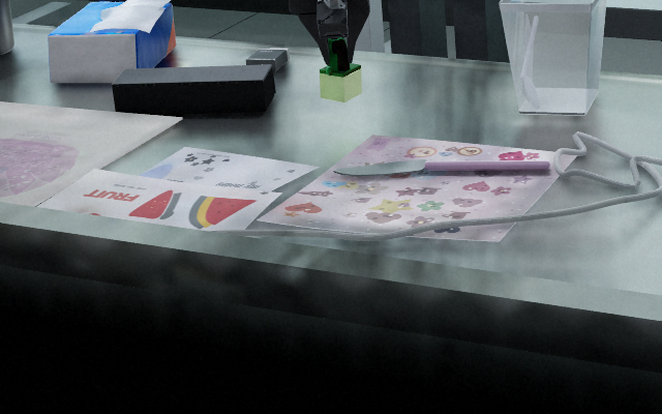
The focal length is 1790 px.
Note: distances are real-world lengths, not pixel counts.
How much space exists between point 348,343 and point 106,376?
23.8 cm

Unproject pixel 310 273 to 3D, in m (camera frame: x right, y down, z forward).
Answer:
(-0.015, 0.048, 1.298)

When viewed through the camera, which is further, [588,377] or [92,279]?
[92,279]

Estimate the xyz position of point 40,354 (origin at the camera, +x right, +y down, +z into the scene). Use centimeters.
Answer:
(-23.7, 12.1, 146.7)

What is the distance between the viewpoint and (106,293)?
140.5 centimetres

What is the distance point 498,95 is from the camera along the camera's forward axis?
5.752 ft

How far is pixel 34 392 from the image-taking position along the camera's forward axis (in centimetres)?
148.7

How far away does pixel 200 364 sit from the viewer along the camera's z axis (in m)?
1.384

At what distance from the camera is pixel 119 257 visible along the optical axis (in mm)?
1384

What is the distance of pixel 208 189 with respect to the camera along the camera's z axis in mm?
1562

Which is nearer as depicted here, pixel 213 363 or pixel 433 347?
pixel 433 347

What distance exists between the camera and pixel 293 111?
1.760 meters

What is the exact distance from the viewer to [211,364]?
1.378 metres

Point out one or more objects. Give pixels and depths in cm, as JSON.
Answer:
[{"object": "white power strip cable", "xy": [655, 174], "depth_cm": 150.7}, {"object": "paring knife", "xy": [378, 171], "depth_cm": 156.4}, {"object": "black glasses case", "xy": [185, 85], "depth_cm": 176.4}]

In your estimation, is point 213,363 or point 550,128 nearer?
point 213,363

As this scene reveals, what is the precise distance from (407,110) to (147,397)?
1.482 ft

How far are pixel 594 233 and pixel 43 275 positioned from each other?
0.438 meters

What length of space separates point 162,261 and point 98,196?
230 millimetres
